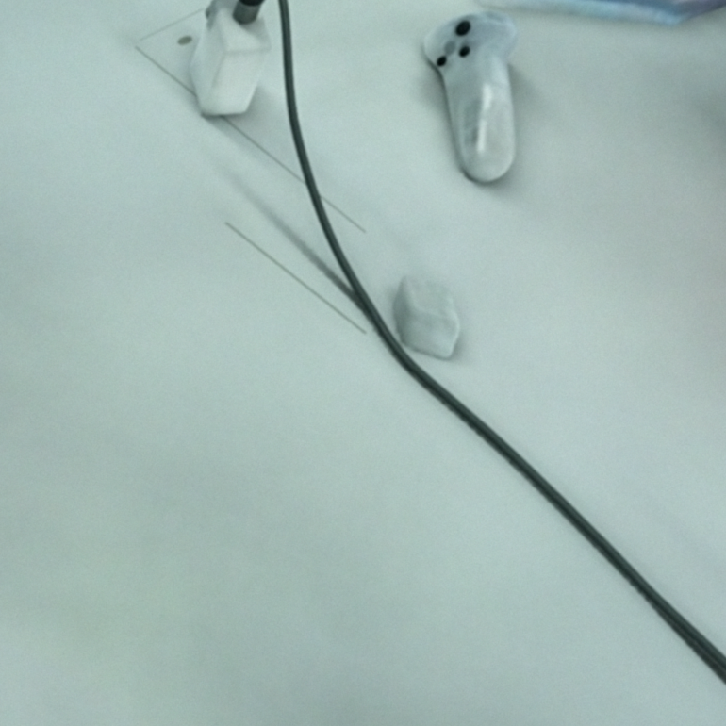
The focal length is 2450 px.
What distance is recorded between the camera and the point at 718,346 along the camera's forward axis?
156.4 cm

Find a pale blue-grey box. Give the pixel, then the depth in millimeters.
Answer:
(669, 6), 1758 millimeters

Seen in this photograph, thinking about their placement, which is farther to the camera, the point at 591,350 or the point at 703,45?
the point at 703,45

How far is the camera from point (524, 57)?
1.73 m

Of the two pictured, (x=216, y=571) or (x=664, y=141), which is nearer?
(x=216, y=571)

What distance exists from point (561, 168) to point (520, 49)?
0.12 meters

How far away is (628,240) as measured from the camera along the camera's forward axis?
1.62m

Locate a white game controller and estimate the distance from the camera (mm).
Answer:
(456,51), 1675 mm

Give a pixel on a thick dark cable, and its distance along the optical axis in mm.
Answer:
[286, 34], 1537 mm

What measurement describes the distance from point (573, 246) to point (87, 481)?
377mm

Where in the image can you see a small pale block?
(417, 319)

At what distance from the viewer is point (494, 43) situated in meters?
1.67

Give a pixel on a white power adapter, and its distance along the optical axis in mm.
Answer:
[235,64], 1607 mm

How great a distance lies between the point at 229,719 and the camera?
52.42 inches

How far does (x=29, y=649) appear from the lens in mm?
1345

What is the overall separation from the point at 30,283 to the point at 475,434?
0.959 ft

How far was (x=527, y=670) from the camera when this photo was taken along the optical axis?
4.522 feet

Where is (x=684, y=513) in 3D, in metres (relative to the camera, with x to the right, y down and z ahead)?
(0.192, 0.090, 1.469)

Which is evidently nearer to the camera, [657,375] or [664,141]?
[657,375]

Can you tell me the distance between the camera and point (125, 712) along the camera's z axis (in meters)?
1.33

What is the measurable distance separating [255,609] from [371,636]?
6.7 centimetres

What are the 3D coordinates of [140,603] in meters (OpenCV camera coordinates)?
(-0.125, 0.135, 1.375)
